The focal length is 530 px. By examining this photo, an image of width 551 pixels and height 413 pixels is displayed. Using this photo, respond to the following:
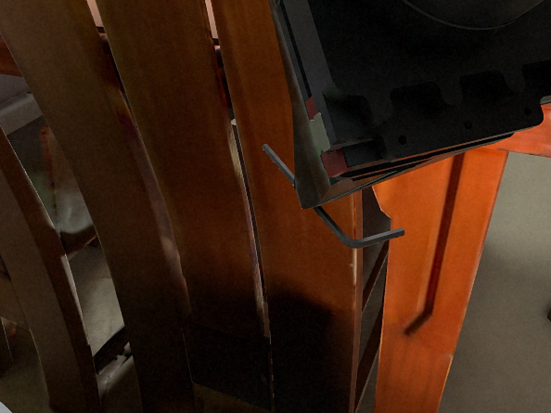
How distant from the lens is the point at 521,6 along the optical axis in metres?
0.115

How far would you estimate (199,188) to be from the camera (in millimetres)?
552

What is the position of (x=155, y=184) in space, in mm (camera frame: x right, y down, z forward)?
(-138, -25, 606)

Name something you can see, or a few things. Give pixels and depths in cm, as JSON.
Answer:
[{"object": "thin bent rod", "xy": [333, 225], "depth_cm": 21.0}]

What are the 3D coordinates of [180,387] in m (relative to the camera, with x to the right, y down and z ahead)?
(-0.145, 0.276, 0.806)

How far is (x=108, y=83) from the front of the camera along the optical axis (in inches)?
19.62

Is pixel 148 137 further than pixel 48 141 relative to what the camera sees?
No

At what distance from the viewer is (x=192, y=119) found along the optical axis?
48.6cm

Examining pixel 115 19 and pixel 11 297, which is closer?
pixel 115 19

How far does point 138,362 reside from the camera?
32.30 inches

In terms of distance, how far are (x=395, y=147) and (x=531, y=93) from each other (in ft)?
0.151

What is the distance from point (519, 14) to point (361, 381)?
2.594 feet

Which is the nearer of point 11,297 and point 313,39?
point 313,39

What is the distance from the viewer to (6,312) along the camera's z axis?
855 mm

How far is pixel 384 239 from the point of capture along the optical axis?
207 mm

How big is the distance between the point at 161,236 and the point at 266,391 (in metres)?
0.252

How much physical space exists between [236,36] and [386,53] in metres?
0.294

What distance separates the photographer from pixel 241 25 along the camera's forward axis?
391 mm
